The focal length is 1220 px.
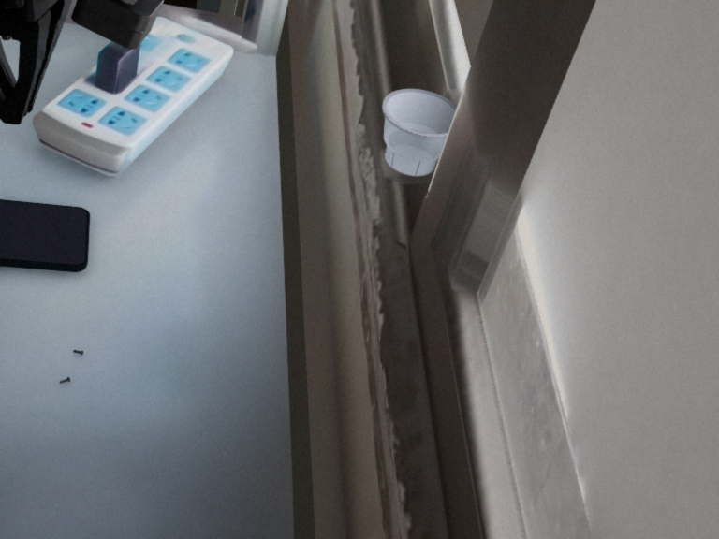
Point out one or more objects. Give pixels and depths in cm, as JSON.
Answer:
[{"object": "white power strip", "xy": [168, 61], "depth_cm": 118.8}, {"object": "phone", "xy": [23, 229], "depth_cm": 100.0}]

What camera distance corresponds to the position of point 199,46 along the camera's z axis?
4.007 ft

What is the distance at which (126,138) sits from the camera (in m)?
1.081

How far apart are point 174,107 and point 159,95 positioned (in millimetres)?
18

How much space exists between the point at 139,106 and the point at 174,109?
1.36 inches

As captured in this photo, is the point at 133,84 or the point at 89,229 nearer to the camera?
the point at 89,229

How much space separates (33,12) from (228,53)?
543 millimetres

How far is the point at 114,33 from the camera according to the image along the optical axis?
699mm

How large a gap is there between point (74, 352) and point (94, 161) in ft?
0.723

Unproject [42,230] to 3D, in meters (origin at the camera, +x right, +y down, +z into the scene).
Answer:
(-0.260, -0.032, 1.005)

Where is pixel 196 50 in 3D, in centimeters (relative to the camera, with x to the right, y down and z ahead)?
(-16.2, -21.8, 121.5)

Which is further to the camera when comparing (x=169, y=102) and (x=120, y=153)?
(x=169, y=102)

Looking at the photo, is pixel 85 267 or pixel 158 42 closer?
pixel 85 267

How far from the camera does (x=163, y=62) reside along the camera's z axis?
1.185 meters

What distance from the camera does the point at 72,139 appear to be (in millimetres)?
1069

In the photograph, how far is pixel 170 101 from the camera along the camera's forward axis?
1139mm

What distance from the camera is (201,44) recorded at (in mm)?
1225

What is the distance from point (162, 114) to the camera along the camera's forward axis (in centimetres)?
112.2
